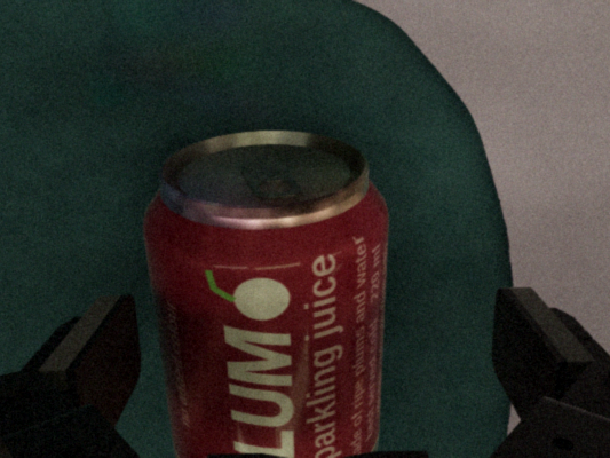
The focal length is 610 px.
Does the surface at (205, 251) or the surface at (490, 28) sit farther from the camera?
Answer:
the surface at (490, 28)
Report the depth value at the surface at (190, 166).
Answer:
~15.3cm
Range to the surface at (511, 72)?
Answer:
~16.6cm
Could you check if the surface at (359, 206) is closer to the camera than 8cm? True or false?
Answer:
false
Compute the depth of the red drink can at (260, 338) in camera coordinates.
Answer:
~13.4cm
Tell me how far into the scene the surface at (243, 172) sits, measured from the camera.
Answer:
~14.7cm
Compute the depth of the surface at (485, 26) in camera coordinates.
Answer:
~16.0cm
